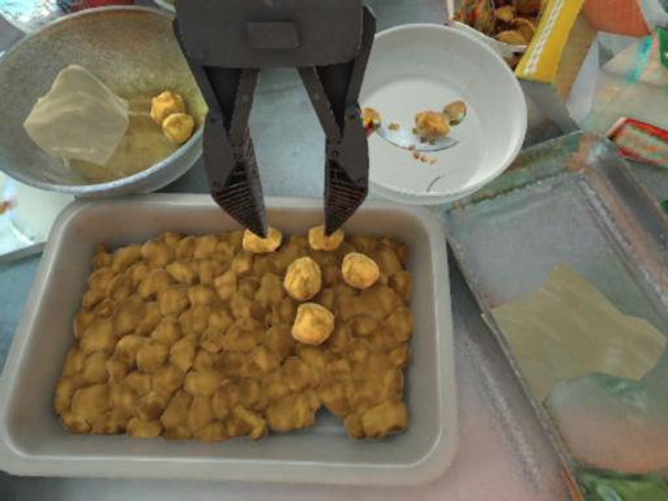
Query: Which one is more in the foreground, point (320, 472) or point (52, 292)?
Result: point (320, 472)
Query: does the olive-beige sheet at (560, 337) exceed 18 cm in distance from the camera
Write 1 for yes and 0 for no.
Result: 1
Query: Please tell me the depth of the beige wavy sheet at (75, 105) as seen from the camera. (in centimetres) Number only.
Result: 32.6
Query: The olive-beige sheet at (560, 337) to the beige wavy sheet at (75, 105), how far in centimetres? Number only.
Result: 43.0
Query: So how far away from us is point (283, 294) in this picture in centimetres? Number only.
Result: 33.1
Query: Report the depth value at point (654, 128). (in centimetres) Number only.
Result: 37.6
